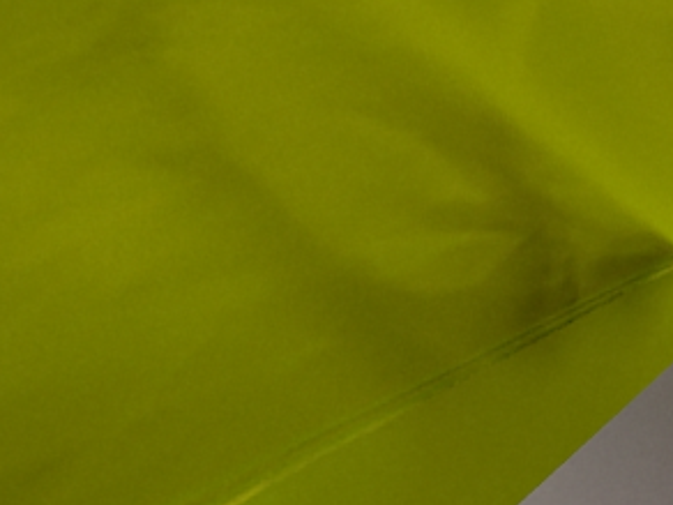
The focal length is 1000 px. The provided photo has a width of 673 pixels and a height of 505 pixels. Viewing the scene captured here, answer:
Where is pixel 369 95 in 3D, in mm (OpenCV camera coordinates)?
(16, -77, 485)

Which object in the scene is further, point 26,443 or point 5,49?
point 26,443

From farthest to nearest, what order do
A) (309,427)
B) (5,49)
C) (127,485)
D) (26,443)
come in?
1. (309,427)
2. (127,485)
3. (26,443)
4. (5,49)

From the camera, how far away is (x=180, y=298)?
0.45m

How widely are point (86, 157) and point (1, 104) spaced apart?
0.133 ft

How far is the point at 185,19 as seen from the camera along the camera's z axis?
16.80 inches

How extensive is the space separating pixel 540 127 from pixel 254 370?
8.16 inches

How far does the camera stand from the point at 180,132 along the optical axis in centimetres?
43.4

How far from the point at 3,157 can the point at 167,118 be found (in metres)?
0.07

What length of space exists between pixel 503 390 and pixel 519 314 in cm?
4.3

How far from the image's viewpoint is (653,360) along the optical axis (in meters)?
0.62

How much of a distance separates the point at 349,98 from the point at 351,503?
0.677ft

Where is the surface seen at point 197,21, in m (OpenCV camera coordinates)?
(-0.061, -0.100, 0.430)

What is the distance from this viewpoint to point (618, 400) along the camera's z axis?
61.1cm

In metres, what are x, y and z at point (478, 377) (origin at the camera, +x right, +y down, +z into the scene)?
(0.078, 0.068, 0.550)

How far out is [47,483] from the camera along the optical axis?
428 millimetres

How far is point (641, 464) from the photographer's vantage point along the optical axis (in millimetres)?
710

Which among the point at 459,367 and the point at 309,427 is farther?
the point at 459,367

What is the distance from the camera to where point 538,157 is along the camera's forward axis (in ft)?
1.80

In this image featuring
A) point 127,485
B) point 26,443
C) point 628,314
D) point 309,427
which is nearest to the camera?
point 26,443

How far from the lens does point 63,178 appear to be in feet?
1.34

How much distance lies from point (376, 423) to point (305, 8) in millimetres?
213

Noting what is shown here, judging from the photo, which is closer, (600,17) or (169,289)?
(169,289)
